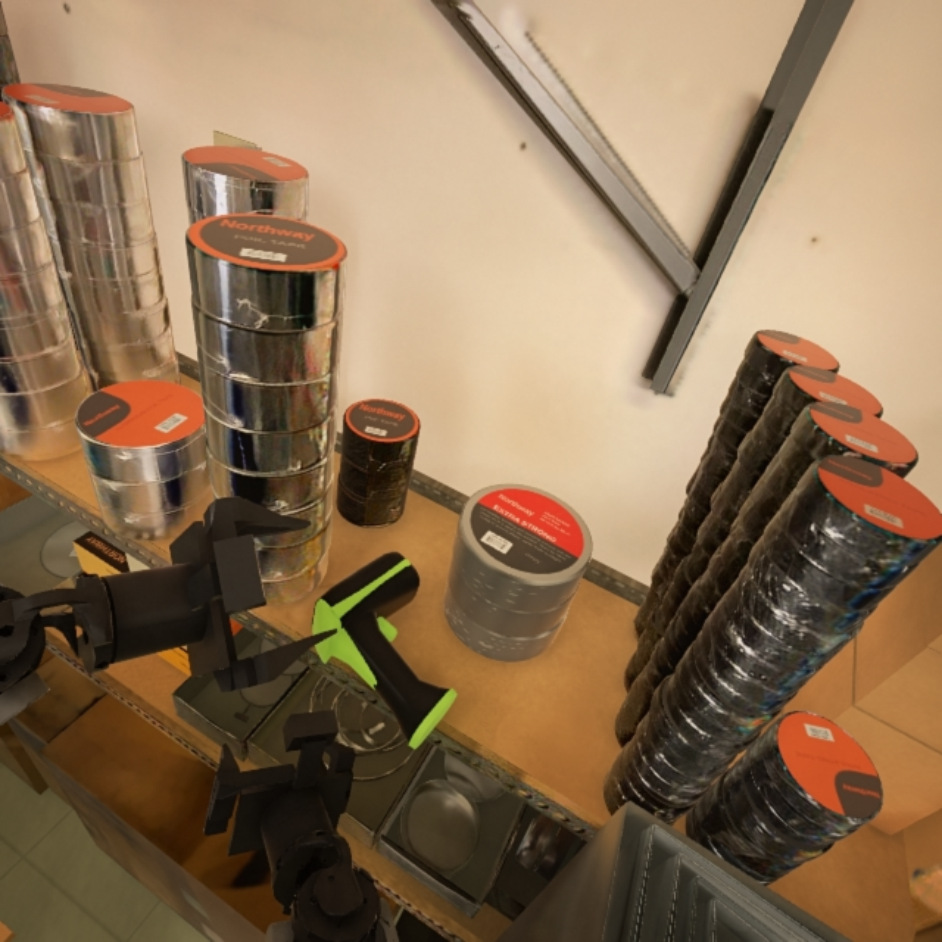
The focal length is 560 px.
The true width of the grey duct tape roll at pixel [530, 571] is 0.14 m.
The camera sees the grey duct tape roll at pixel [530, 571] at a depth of 0.57 m.
